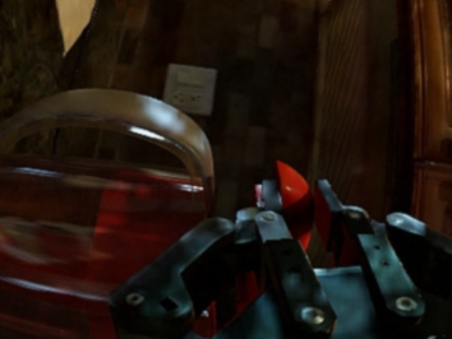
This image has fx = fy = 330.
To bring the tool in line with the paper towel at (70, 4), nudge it left.
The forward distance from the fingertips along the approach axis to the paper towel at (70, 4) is 30.9 cm.
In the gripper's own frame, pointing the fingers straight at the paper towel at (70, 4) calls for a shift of 27.5 cm to the left and 16.9 cm up.
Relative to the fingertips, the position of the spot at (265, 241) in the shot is lower.
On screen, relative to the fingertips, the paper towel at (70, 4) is higher.
